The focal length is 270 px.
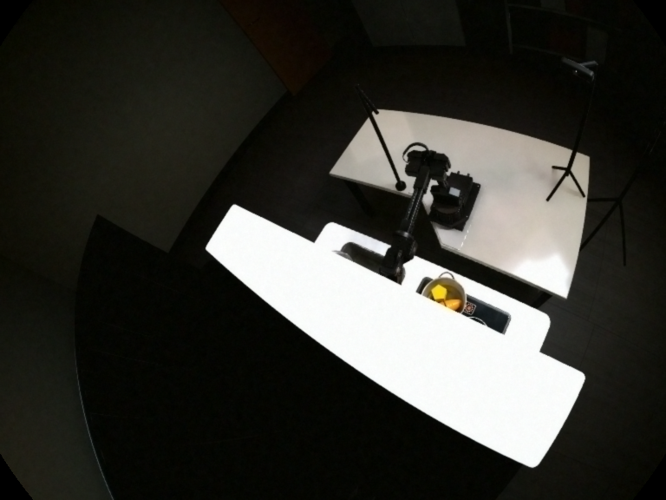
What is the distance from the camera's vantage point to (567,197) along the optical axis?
0.708 meters

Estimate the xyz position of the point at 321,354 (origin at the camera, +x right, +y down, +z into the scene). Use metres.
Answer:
(-0.062, 0.555, 1.355)

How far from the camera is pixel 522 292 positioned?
1.033 m

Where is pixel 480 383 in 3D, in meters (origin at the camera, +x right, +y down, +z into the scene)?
(0.172, 0.155, 0.254)

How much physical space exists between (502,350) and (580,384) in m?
0.120

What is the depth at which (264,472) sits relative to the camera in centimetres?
81.4

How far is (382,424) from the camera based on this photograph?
1067 millimetres

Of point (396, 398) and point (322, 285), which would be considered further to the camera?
point (396, 398)

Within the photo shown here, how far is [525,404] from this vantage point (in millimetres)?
217

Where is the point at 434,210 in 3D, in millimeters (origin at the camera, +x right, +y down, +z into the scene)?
(364, -142, 915)

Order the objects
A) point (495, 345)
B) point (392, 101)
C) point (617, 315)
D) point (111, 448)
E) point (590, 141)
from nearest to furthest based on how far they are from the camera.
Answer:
point (495, 345) → point (111, 448) → point (617, 315) → point (590, 141) → point (392, 101)

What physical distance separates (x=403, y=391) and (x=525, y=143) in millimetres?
1107

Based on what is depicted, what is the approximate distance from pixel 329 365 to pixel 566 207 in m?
1.293

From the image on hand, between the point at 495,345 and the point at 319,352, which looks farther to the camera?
the point at 319,352

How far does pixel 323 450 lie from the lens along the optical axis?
1.113 metres

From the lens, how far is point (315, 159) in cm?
203.8

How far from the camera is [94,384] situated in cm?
63.4

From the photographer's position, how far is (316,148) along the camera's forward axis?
2088mm

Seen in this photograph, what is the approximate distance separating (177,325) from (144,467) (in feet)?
3.687

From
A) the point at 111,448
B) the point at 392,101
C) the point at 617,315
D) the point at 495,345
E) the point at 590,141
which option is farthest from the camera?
the point at 392,101

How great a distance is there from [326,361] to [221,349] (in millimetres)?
820

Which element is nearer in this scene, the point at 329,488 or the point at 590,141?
the point at 329,488

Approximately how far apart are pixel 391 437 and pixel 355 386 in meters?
0.312
